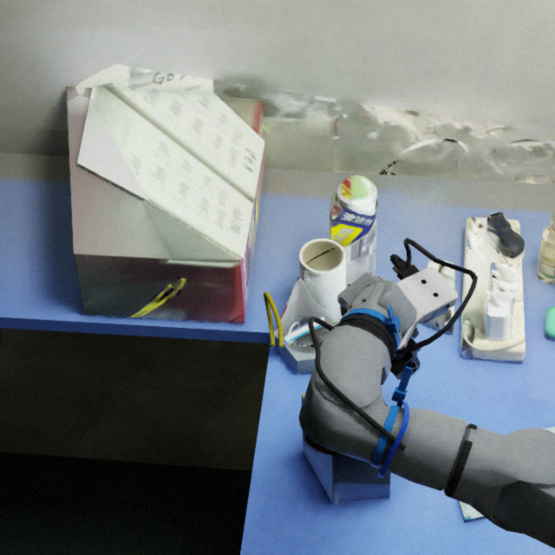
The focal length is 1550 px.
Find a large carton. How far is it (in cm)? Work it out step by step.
Position in the image: (201, 173)
Edge pixels: (71, 198), (259, 209)
Size in pixels = √((259 - 71)² + (209 - 198)²) = 188 px
Actual size ≈ 23.6 cm
Depth = focal length × actual size / size in pixels = 1550 × 23.6 / 188 = 194.6 cm
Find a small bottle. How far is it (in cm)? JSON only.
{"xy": [551, 269], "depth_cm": 197.2}
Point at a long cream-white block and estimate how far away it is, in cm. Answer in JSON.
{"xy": [486, 239], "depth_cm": 200.1}
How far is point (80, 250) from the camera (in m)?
1.848
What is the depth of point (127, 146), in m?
1.967
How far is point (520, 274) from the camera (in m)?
1.964
